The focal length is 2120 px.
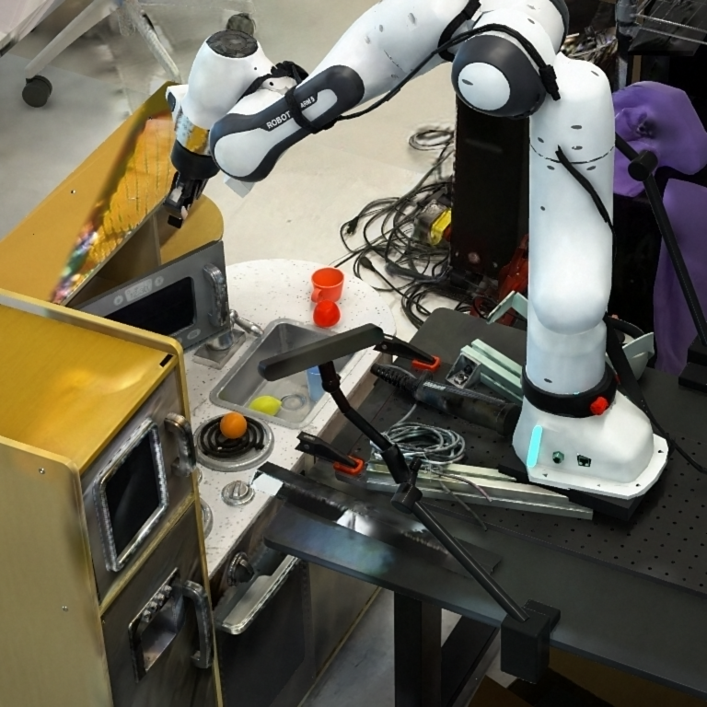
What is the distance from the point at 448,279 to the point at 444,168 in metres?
0.43

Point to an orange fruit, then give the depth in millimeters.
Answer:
(233, 427), 3382 millimeters

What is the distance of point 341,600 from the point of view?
3750 millimetres

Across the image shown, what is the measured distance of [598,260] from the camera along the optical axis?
9.126ft

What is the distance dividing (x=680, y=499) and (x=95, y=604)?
857mm

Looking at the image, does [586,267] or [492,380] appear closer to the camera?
[586,267]

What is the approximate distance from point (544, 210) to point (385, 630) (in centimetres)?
130.7

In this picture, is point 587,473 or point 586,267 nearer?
point 586,267

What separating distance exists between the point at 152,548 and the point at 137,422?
8.78 inches

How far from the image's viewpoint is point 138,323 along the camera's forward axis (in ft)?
10.32

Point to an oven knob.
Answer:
(242,574)

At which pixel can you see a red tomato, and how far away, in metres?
(325,316), 3.624 metres

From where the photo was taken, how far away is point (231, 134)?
283.3 centimetres

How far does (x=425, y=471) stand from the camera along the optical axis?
120.92 inches

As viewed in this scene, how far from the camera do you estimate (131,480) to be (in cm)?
287.7

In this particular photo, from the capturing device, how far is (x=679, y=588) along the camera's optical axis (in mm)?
2944

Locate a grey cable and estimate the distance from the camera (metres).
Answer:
[426, 429], 3.145 metres

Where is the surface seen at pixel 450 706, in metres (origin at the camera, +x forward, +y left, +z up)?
(3.684, -0.169, -0.613)

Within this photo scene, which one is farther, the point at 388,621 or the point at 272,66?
the point at 388,621

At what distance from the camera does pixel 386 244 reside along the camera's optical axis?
4.77 meters

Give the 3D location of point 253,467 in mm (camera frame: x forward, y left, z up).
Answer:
(3373, 159, -181)
